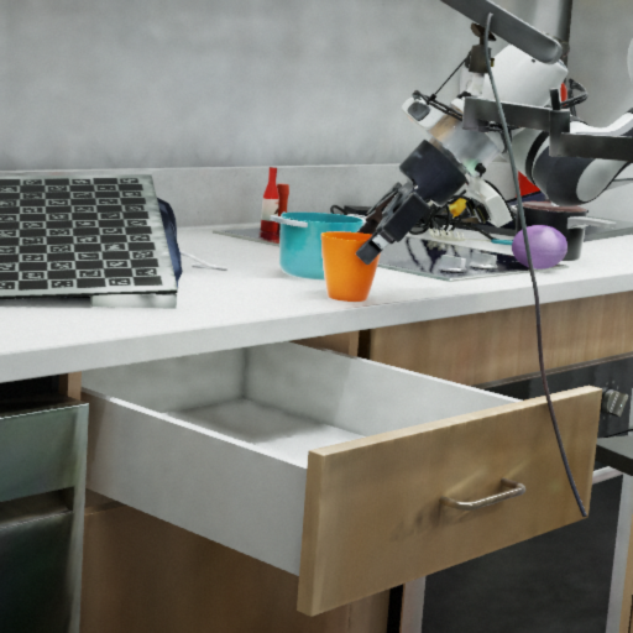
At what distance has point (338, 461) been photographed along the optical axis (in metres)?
1.24

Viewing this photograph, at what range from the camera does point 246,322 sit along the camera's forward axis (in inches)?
62.52

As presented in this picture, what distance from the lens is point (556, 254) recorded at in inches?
82.66

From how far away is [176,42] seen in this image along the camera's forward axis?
2.26m

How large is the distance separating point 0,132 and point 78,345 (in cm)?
73.4

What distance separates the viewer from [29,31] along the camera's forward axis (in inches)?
80.90

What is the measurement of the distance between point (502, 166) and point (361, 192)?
0.45 metres

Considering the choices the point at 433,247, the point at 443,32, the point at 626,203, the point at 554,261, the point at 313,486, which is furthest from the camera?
the point at 626,203

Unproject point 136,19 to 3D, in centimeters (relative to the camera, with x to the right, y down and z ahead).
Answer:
(-28.0, -46.3, 219.6)

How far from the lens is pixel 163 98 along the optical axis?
226.5 cm

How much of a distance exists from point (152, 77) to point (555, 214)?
26.62 inches

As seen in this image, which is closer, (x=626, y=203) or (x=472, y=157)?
(x=472, y=157)

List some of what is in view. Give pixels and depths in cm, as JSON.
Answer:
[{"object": "orange cup", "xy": [357, 281], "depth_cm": 174.9}, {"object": "calibration board", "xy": [89, 228], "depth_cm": 176.9}, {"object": "red sauce bottles", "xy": [267, 226], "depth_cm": 231.9}]

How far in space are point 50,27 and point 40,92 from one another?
9.5cm

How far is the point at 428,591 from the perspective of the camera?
193.0 cm

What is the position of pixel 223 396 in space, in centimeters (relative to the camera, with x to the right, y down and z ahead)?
(-12.3, 10.5, 186.1)

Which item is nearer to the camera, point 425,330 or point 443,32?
point 425,330

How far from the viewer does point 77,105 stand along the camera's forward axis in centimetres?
214.2
